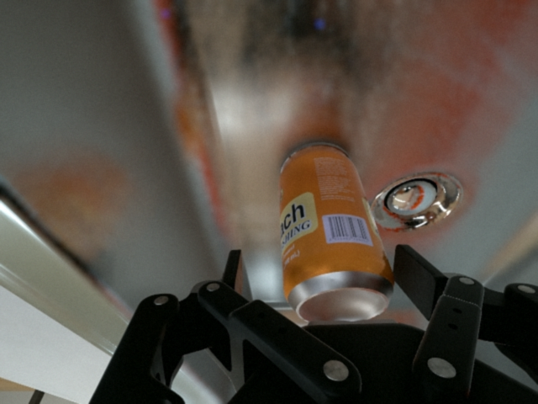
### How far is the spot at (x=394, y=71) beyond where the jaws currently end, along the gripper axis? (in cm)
1.5 cm

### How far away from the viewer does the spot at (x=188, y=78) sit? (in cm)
15.8 cm

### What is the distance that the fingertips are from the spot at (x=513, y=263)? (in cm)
24.0 cm

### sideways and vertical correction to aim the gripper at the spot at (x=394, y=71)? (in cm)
Right 4.3 cm; up 10.3 cm

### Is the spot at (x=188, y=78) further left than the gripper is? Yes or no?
Yes

